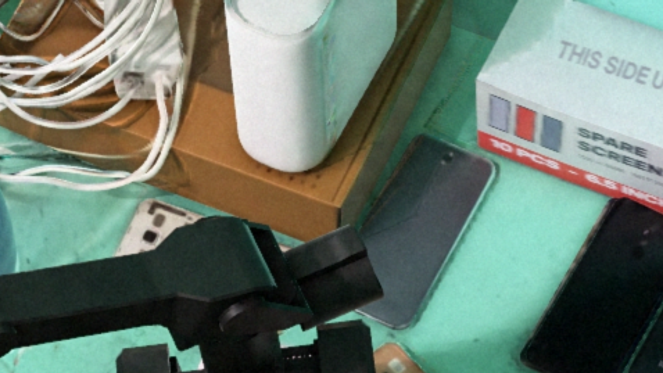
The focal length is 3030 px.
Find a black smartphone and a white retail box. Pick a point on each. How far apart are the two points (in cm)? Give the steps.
Black smartphone: pixel (623, 294), depth ~ 235.6 cm
White retail box: pixel (526, 144), depth ~ 239.3 cm
Difference across the image ~ 13.9 cm
Depth difference = 239.3 - 235.6 = 3.7 cm
Distance = sqrt(difference across the image**2 + depth difference**2) = sqrt(13.9**2 + 3.7**2) = 14.4 cm
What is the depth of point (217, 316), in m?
2.028
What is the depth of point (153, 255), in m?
2.015
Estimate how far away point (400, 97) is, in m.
2.375
